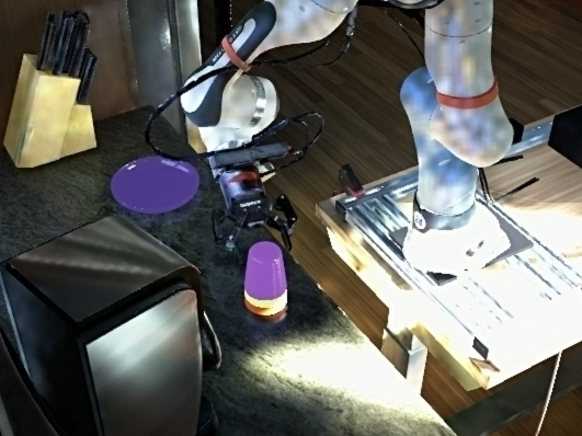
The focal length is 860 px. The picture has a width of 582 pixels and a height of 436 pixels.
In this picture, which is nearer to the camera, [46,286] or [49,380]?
[46,286]

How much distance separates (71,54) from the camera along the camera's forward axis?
178.5 centimetres

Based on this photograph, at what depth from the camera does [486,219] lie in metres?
1.71

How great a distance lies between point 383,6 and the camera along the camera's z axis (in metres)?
1.93

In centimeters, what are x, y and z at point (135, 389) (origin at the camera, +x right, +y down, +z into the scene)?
(-20.3, 22.4, 111.5)

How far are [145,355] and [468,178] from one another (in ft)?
2.50

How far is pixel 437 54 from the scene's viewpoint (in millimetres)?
1423

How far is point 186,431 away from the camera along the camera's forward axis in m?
1.26

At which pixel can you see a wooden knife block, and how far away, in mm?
(59,126), 1840 mm

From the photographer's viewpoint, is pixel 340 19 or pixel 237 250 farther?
pixel 237 250

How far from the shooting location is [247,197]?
154.4 cm

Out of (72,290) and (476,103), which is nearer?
(72,290)

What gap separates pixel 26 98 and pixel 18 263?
809 millimetres

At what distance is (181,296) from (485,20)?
677 millimetres

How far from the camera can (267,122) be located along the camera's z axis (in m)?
1.55

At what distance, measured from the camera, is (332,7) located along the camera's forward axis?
1.36 metres

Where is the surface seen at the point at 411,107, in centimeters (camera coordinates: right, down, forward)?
(22.1, -20.2, 157.3)

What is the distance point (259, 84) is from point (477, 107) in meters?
0.38

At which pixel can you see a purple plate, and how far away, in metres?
(168,184), 1.820 metres
